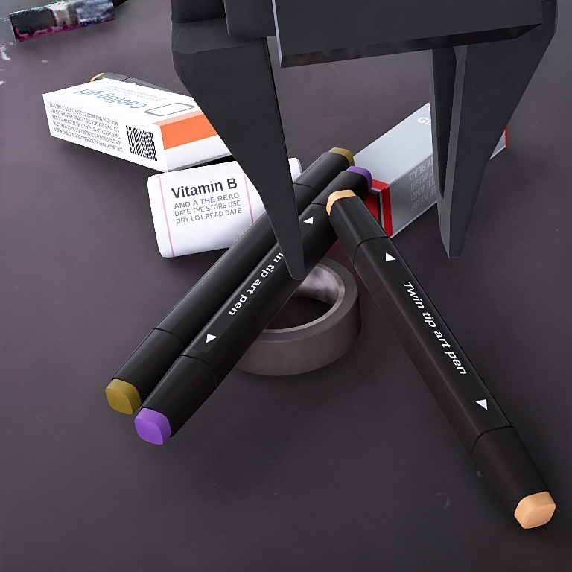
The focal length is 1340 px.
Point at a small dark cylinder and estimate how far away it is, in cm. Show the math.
Position in the image: (66, 12)
Opposite edges: (11, 28), (113, 5)
Apparent size = √((113 − 11)² + (28 − 5)²) = 105 px
Physical size ≈ 5.8 cm
Depth = focal length × physical size / apparent size = 1340 × 5.8 / 105 = 74.0 cm
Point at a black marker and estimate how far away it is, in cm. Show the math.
Position in the image: (401, 300)
Opposite edges: (417, 371), (460, 345)
Apparent size = √((460 − 417)² + (371 − 345)²) = 50 px
Physical size ≈ 1.7 cm
Depth = focal length × physical size / apparent size = 1340 × 1.7 / 50 = 45.6 cm
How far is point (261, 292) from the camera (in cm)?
46.8
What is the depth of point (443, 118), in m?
0.34
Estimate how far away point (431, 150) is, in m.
0.55
